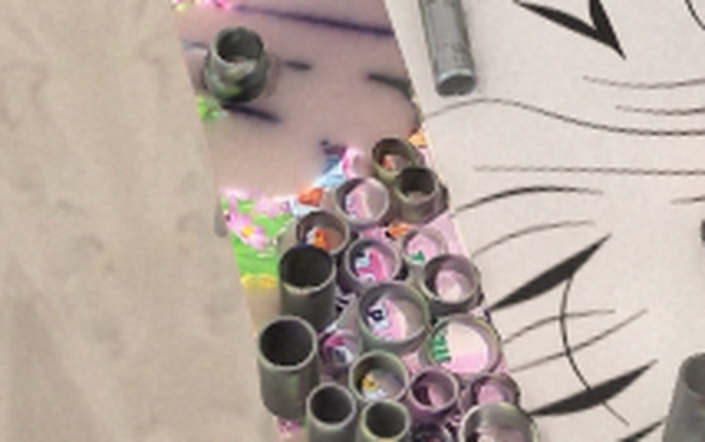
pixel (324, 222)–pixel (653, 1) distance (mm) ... 208
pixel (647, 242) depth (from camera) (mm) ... 1083
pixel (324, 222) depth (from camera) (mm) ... 1085
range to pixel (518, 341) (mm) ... 1053
